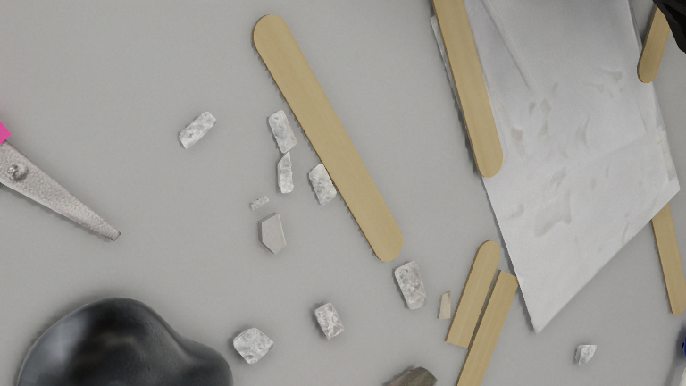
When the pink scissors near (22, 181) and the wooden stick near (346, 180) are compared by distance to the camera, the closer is the pink scissors.
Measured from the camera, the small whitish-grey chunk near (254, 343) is 511 millimetres away.
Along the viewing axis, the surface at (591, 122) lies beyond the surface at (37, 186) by 213 millimetres.
